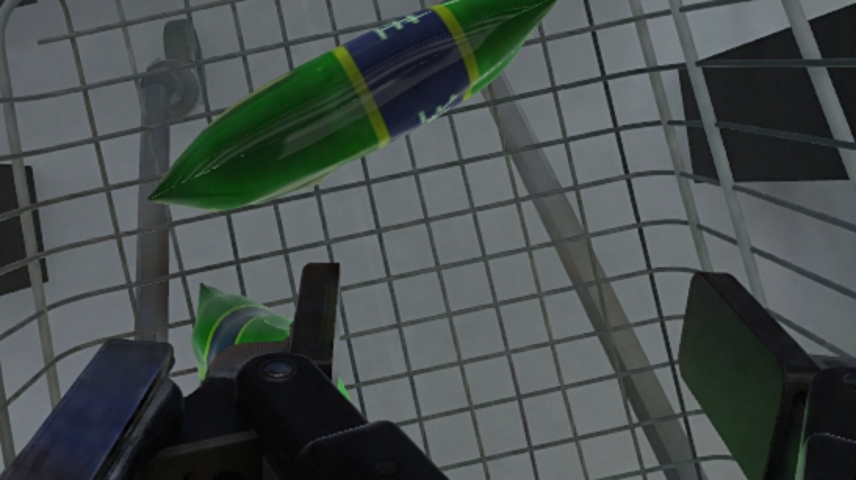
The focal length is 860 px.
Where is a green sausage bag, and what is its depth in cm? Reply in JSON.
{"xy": [280, 135], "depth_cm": 32.5}
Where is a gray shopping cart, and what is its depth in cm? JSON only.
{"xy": [183, 88], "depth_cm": 72.2}
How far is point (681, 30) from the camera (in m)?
0.369
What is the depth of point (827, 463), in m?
0.093
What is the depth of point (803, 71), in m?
0.598
